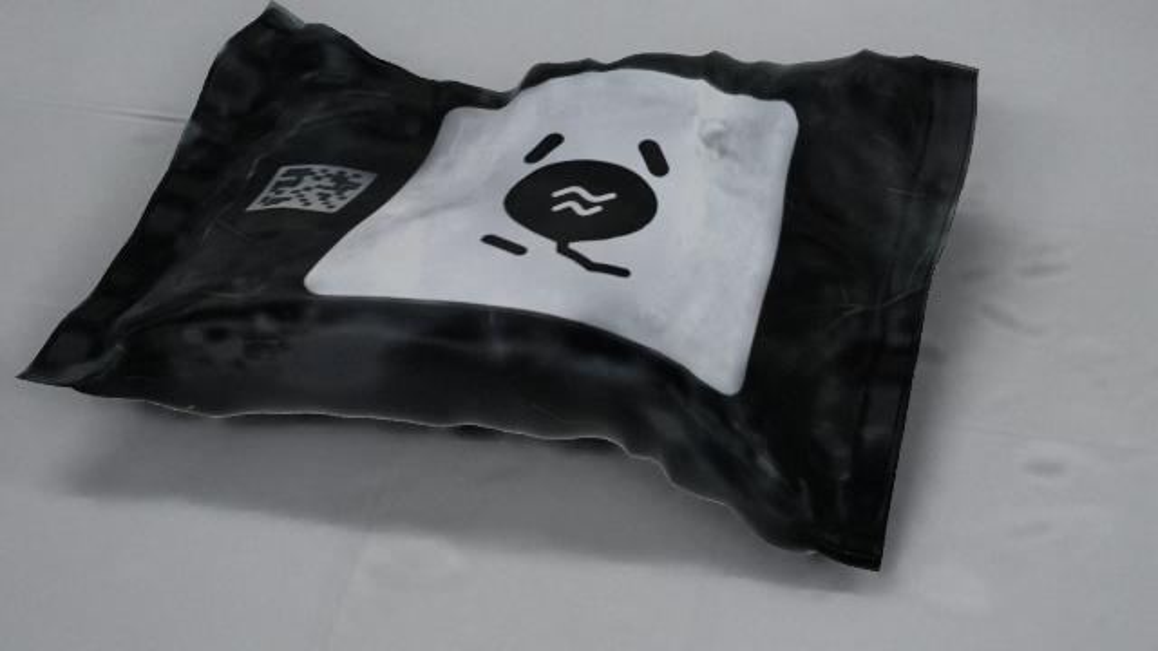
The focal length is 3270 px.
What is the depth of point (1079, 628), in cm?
43.9
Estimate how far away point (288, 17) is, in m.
0.518
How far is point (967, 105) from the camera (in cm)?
48.7
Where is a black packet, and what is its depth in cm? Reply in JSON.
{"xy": [608, 306], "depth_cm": 44.6}
